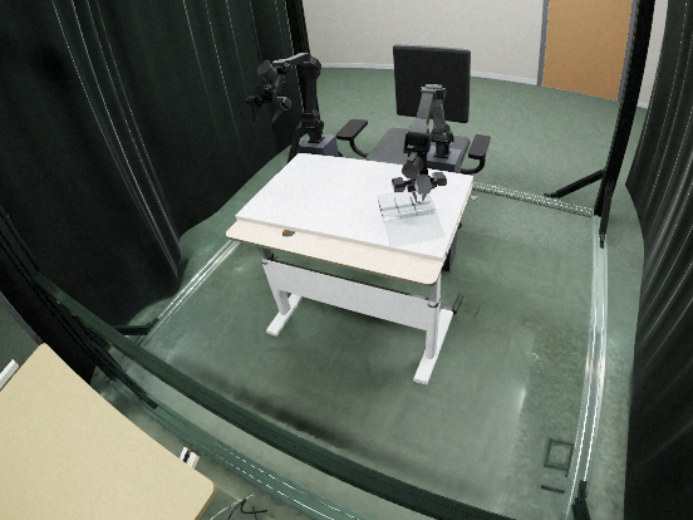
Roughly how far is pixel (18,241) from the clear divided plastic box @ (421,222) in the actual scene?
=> My estimate is 1.48 meters.
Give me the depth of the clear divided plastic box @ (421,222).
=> About 1.31 meters.
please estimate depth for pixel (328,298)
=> Approximately 1.67 meters.
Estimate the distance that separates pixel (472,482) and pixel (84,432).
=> Somewhere around 1.25 meters.
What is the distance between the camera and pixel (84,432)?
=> 0.79 meters from the camera.
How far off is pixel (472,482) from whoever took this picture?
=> Pixel (472,482) sits about 1.26 meters away.
